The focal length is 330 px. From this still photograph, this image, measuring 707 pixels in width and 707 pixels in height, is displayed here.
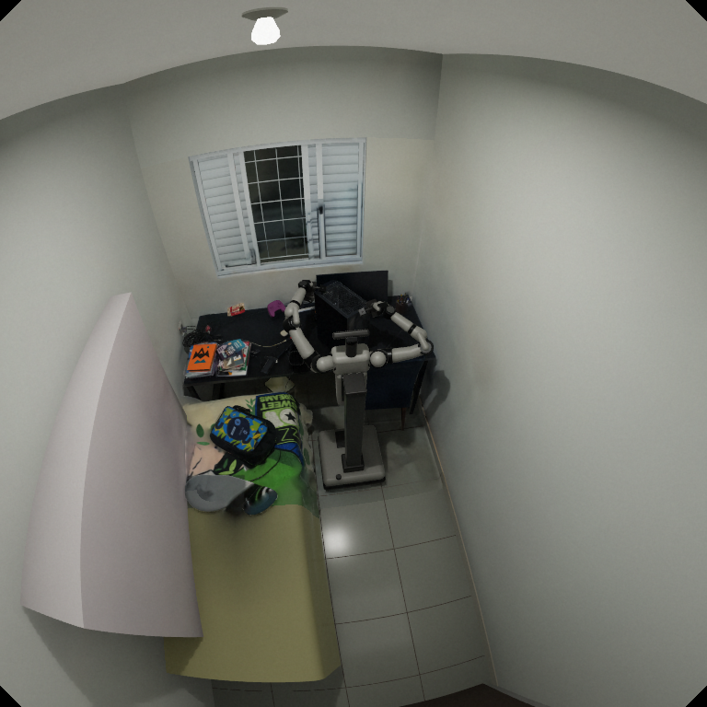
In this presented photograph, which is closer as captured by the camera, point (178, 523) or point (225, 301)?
point (178, 523)

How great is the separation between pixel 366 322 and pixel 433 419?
3.502 ft

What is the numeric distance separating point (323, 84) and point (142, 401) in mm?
2036

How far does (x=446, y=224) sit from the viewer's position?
197.5cm

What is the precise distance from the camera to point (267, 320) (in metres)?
2.62

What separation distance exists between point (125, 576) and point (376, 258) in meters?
2.54

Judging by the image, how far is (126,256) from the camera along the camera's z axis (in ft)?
5.21

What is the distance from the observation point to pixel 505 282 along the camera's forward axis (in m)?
1.42

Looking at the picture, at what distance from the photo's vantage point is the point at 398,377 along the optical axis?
234.2 centimetres

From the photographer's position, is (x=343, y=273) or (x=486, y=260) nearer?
(x=486, y=260)

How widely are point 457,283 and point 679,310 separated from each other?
1.45 meters

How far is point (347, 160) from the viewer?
6.503 feet

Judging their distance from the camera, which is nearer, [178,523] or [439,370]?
[178,523]

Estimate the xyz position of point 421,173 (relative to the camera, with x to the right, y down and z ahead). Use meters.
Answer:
(0.469, -1.248, 2.058)

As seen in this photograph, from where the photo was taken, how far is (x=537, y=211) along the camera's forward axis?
1.09 metres

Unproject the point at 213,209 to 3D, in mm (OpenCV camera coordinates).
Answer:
(-992, -1018, 2070)

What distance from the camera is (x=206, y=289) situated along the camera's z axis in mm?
2493
